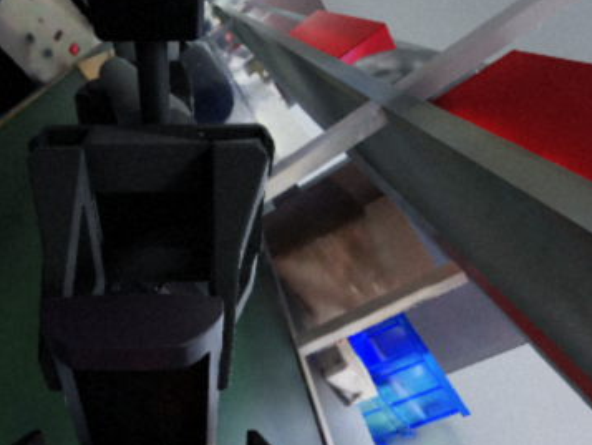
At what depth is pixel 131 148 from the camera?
0.13 metres

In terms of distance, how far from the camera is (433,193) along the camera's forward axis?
947 millimetres

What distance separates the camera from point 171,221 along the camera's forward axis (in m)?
0.17

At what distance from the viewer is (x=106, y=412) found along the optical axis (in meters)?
0.10

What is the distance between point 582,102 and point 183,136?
2.020 feet

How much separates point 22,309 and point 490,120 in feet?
2.25

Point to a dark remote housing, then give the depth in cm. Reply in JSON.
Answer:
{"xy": [136, 367], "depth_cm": 7.2}

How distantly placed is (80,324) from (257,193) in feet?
0.23

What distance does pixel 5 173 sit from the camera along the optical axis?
36.3cm

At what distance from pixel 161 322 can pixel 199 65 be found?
1432 mm

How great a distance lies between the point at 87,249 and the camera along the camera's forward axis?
0.13 m

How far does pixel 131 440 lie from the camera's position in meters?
0.11

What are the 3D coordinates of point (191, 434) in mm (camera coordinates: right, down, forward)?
(-35, 66, 110)

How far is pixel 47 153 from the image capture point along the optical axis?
0.11m

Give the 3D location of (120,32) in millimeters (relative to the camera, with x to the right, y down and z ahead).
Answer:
(-68, -71, 126)
